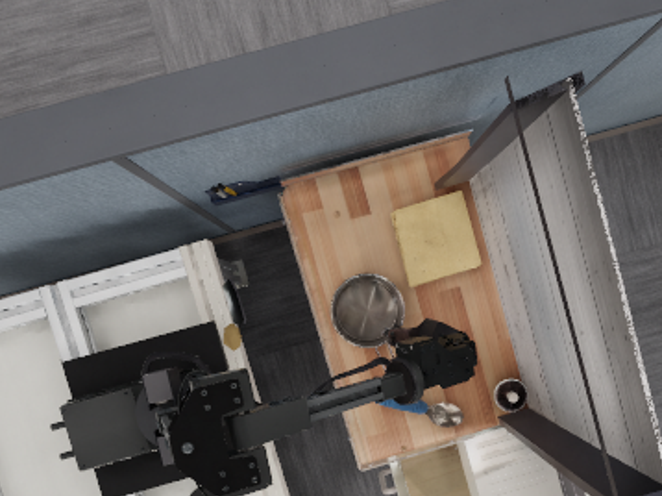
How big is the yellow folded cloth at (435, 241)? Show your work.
True span ≈ 10.4 cm
Edge pixels: (425, 202), (445, 275)
Span in the image = √((445 - 425)² + (275 - 202)²) = 76 px
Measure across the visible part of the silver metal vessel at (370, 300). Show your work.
True span ≈ 10.2 cm
Edge pixels: (357, 346), (378, 273)
Span in the image = √((378 - 357)² + (346 - 273)²) = 76 px
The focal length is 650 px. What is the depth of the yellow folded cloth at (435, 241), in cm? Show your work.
Distance = focal length × true span / span in the image = 650 × 10.4 / 76 = 88.9 cm
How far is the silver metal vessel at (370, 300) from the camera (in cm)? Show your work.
Distance = focal length × true span / span in the image = 650 × 10.2 / 76 = 87.2 cm
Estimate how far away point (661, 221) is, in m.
1.460
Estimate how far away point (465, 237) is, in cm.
90.2
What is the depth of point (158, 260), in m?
0.900
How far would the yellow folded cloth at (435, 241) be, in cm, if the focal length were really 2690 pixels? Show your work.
Distance = focal length × true span / span in the image = 2690 × 10.4 / 76 = 368.1 cm
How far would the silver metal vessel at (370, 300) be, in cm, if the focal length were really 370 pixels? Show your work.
Distance = focal length × true span / span in the image = 370 × 10.2 / 76 = 49.7 cm
